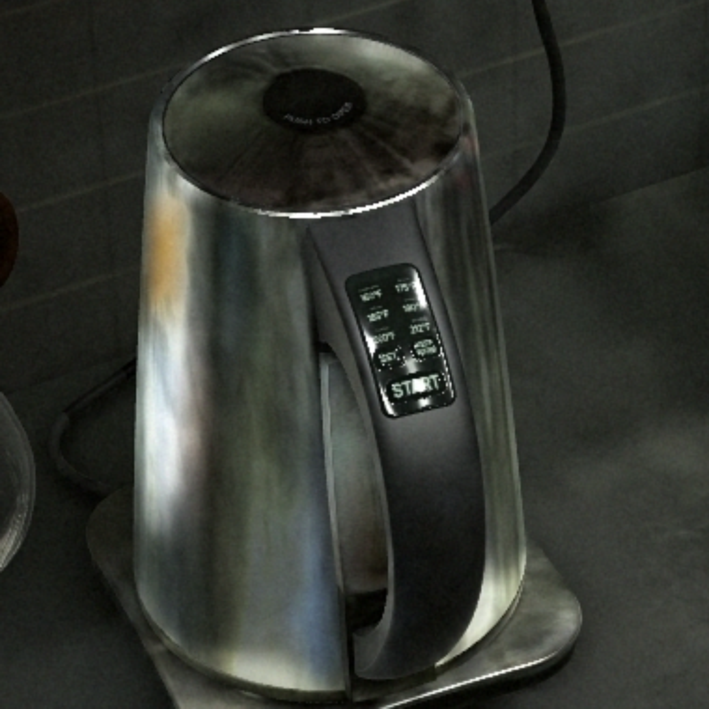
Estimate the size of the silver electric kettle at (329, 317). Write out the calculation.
Physical size ≈ 25.6 cm
Edge pixels: (329, 26), (329, 703)
Size in the image = 703 - 26 = 677 px
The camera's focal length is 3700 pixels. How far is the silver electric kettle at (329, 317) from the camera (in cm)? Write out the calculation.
Depth = focal length · physical size / size in the image = 3700 · 25.6 / 677 = 139.9 cm
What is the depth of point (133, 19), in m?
1.493
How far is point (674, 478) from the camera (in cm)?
153.2
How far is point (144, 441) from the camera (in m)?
1.390
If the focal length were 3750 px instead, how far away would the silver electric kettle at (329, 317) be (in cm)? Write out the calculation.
Depth = focal length · physical size / size in the image = 3750 · 25.6 / 677 = 141.8 cm
